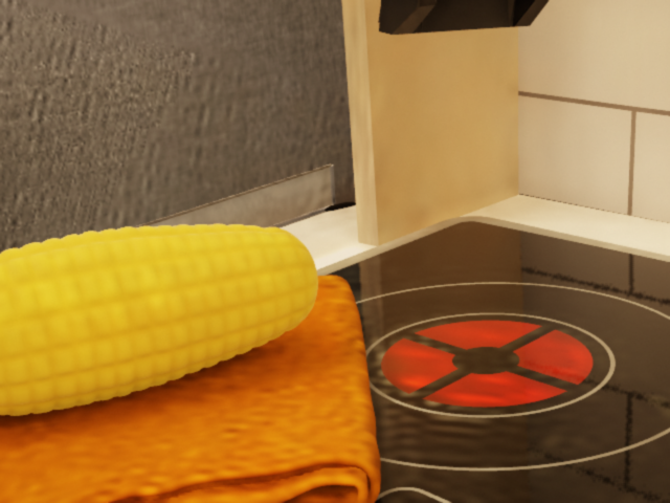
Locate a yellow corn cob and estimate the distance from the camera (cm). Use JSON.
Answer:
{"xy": [110, 319], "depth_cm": 24.5}

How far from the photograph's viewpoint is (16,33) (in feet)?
1.618

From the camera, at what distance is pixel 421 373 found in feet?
0.938

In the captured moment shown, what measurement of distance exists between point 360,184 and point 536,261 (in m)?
0.065

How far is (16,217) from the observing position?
1.651 ft

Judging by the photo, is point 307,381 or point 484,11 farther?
point 307,381

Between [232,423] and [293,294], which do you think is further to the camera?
[293,294]

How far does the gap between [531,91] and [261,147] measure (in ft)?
0.657

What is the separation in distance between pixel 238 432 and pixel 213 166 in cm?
34.3

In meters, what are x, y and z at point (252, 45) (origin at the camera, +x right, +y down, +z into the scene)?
(-0.039, -0.098, 0.579)

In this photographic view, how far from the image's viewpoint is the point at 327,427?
9.36 inches

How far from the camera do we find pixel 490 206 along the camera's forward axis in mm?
423

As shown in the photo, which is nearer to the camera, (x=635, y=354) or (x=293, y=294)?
(x=293, y=294)

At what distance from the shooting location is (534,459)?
0.799 feet

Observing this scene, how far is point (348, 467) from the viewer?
0.736 feet

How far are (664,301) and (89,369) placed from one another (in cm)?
15.5

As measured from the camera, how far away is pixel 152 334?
25.0cm

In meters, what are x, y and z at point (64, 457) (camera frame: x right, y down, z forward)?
(-0.053, 0.040, 0.236)
